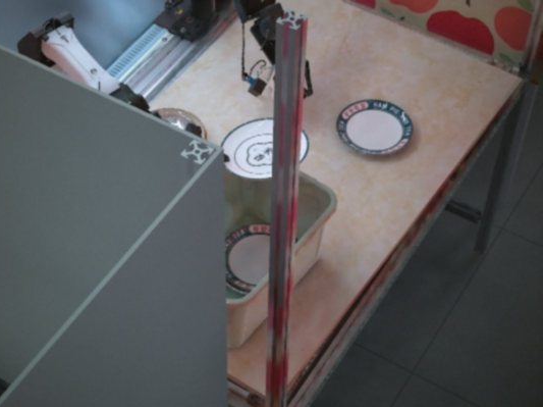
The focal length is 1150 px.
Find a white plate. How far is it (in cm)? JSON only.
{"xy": [384, 137], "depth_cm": 266.6}
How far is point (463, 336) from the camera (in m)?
3.22
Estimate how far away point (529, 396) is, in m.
3.09
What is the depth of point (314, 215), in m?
2.39
